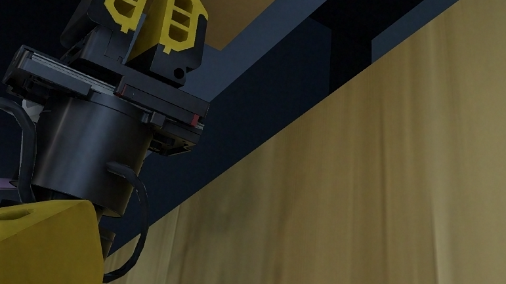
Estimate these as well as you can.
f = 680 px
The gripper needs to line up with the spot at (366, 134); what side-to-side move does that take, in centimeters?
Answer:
right by 1.7
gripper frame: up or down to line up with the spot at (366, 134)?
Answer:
down
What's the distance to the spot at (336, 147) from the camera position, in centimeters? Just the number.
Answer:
38.5
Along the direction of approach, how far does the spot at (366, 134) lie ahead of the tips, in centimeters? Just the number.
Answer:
24.3
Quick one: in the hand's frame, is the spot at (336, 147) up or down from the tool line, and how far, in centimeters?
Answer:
down by 12.4
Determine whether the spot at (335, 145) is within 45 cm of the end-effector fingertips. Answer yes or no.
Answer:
yes
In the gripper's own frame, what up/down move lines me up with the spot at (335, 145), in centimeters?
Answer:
down by 12.4
